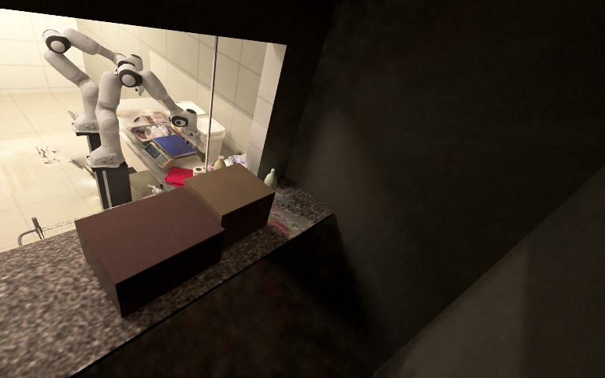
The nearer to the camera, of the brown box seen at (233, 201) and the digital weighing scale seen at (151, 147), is the brown box.
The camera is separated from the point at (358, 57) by 4.9 ft.
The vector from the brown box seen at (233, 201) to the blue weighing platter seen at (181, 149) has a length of 4.0 ft.
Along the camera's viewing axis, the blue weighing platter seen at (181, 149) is 7.5 ft out.
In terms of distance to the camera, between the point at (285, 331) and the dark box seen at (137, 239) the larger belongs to the point at (285, 331).
